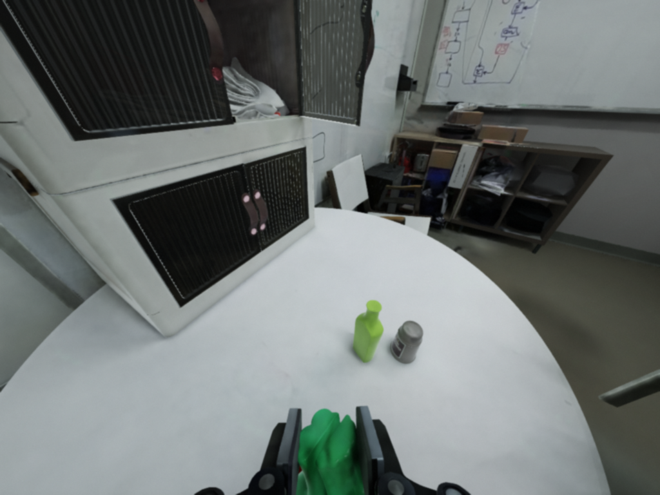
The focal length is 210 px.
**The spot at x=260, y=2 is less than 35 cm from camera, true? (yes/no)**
no

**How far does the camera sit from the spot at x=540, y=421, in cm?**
29.0 cm

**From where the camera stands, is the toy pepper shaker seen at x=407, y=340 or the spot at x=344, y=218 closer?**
the toy pepper shaker seen at x=407, y=340

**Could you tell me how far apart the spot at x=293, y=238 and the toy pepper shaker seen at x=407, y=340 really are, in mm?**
400 mm

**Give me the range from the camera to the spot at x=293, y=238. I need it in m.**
0.603 m

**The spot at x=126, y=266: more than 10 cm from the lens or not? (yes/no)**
yes

